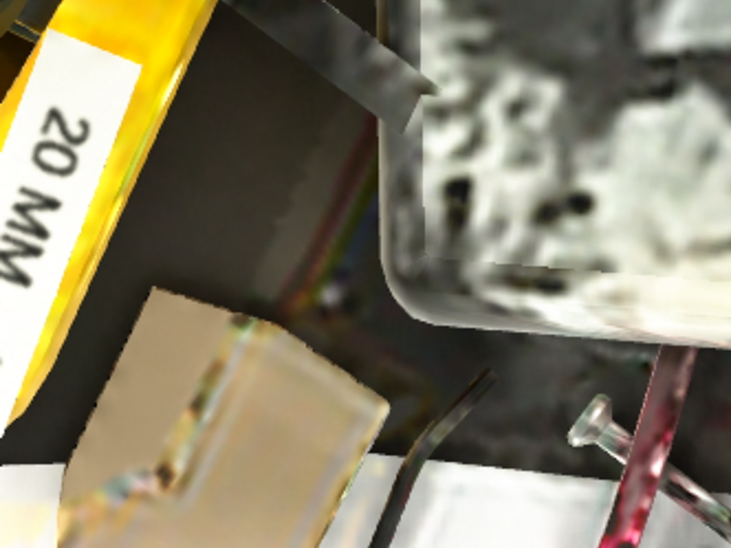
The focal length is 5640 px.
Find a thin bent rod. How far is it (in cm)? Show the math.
Pixel: (412, 472)
Opposite edges: (370, 542), (487, 367)
Size in the image = sqrt((487 - 370)**2 + (542 - 367)**2) = 211 px
True size ~ 2.4 cm
Depth = focal length * true size / size in the image = 5640 * 2.4 / 211 = 64.2 cm
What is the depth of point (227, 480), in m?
0.637
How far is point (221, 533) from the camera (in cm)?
63.6
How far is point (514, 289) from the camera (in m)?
0.599
